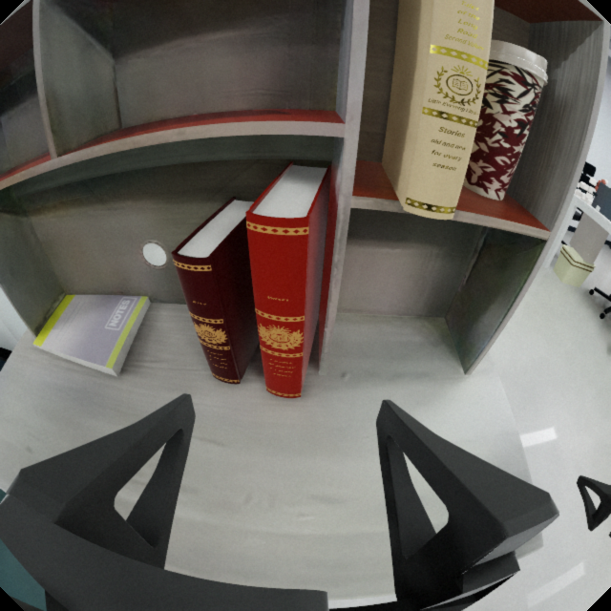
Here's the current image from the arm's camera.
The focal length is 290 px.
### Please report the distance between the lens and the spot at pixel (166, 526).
It's roughly 7.2cm from the lens.

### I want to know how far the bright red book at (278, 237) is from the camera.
I'd estimate 22.1cm.

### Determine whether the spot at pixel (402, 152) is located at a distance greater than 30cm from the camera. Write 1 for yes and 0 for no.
0

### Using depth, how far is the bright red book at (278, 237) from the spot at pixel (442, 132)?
approx 15.2cm

